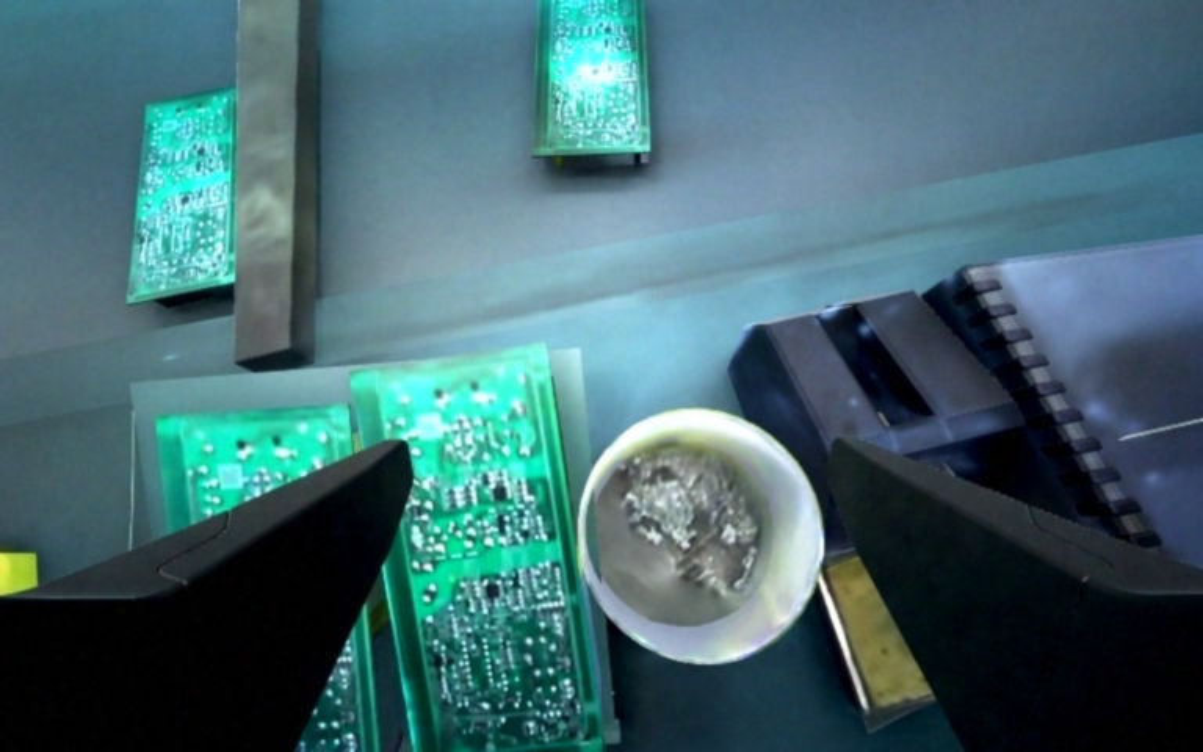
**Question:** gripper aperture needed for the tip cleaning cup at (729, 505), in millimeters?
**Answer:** 105 mm.

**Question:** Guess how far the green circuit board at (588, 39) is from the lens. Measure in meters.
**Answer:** 0.397 m.

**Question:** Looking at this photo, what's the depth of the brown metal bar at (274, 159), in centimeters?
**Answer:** 36.5 cm.

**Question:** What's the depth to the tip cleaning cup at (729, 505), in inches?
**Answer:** 10.7 in.

